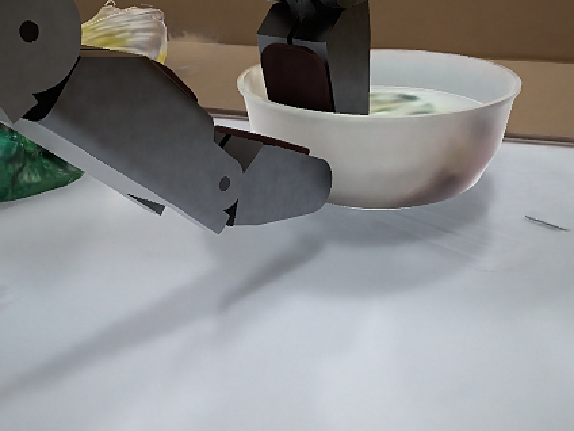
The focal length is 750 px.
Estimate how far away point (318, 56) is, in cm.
27.1
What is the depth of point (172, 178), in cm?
22.0
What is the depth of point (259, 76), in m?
0.349
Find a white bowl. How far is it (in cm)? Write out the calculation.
Position in the image: (467, 137)
Edge pixels: (251, 129), (504, 129)
Size in pixels = 504 − 251 = 253 px
Physical size ≈ 10.3 cm
Depth = focal length × physical size ÷ size in pixels = 750 × 10.3 ÷ 253 = 30.5 cm
